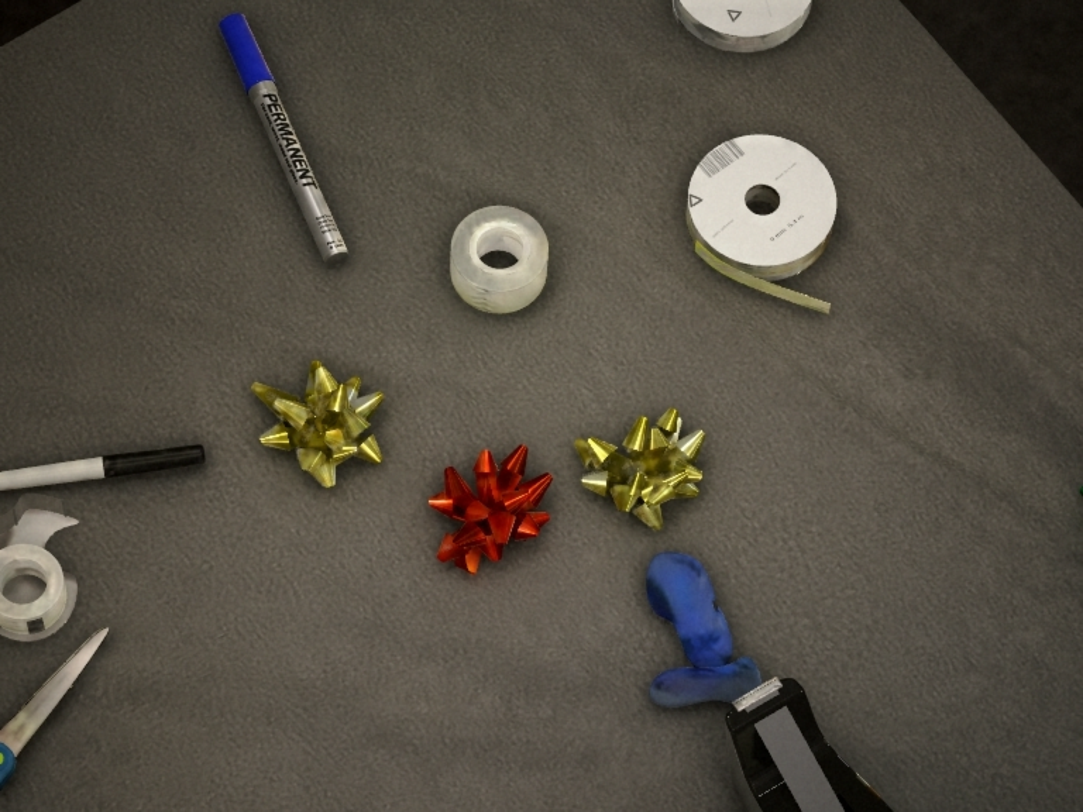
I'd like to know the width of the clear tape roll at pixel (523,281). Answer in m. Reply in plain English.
Maybe 0.05 metres.
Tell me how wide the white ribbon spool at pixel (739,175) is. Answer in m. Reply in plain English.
Probably around 0.08 metres.
